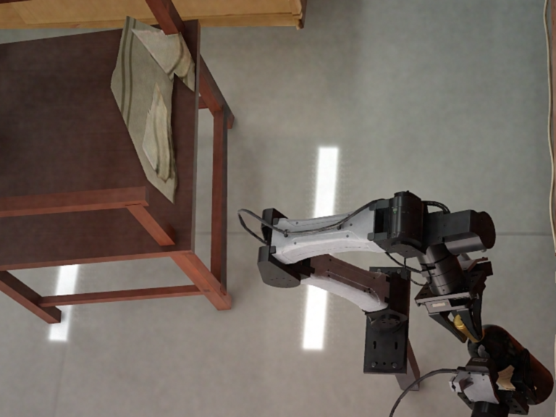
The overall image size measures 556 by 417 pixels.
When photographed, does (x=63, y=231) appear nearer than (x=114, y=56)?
Yes

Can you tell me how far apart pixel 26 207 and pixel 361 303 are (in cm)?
67.7

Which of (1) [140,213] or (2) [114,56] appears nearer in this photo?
(1) [140,213]

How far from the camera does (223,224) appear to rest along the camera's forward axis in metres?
2.600

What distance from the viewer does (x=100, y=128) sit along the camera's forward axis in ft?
7.732

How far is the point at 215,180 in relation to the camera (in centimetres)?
264.0

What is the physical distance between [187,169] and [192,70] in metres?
0.240

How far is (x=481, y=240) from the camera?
60.97 inches

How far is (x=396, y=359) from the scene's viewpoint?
1.965 m

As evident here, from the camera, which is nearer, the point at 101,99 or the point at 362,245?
the point at 362,245

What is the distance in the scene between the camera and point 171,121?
2326 mm

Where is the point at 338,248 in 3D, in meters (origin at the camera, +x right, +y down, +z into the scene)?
(0.093, 0.062, 1.623)

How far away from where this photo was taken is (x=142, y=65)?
238.0 centimetres

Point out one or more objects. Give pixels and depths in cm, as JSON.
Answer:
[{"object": "striped towel", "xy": [154, 73], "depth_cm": 236.1}, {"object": "wooden chair", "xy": [67, 188], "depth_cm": 231.2}]

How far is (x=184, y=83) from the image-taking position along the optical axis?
7.738 feet

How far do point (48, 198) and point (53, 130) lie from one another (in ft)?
1.260

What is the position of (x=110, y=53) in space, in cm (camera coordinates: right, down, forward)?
(-38.5, -35.7, 243.4)

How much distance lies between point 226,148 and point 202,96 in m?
0.147
